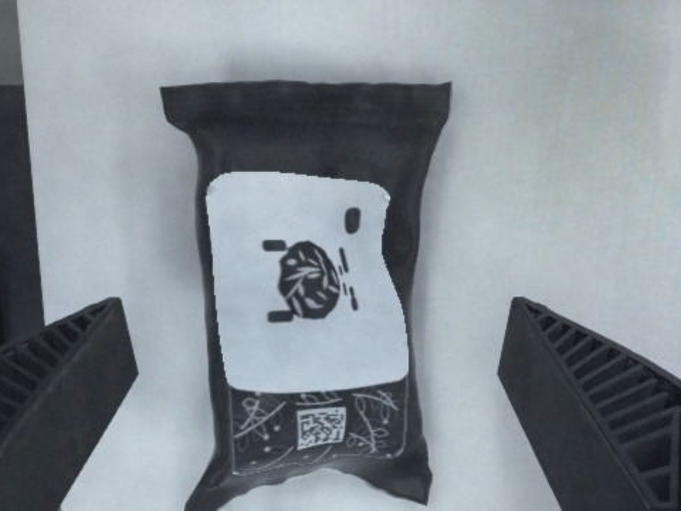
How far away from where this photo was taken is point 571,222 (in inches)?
6.64

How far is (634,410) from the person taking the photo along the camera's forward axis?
89 mm

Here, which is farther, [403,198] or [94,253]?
[94,253]

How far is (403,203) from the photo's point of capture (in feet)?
0.461

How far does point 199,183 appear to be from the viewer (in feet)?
0.425

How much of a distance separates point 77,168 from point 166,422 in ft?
0.319

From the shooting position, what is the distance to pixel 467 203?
6.58 inches

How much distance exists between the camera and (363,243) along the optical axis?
0.142m

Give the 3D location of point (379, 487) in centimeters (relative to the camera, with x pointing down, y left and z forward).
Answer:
(8.2, -1.4, 16.8)

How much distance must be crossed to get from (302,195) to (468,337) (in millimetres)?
84

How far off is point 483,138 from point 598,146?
0.131 feet

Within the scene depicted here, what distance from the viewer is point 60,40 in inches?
6.16

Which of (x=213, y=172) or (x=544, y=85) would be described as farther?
(x=544, y=85)

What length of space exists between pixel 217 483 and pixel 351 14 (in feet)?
0.495

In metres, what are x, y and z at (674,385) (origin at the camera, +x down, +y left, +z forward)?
(0.026, -0.067, 0.095)

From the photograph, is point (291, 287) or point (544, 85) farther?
point (544, 85)

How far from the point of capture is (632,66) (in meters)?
0.161
